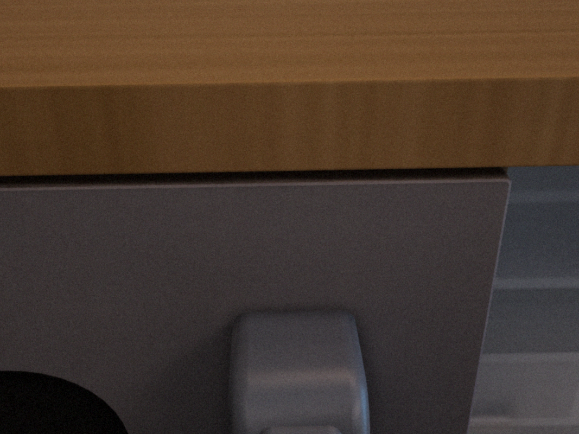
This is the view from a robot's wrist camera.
[request] Along the viewing direction, how far away is the surface at <352, 225>?
A: 88 millimeters B: 179 millimeters C: 43 millimeters
[reply] A
[request] Range to the surface at <89, 141>?
A: 56 millimeters B: 112 millimeters C: 79 millimeters
[reply] C
[request] Estimate, in the real 3D scene, the distance from the surface at <352, 225> to the surface at <360, 114>.
A: 33 millimeters B: 16 millimeters C: 65 millimeters
[reply] B
[request] How far is the surface at <52, 128> located from the surface at <89, 141> in millimetres?
[reply] 5 millimeters
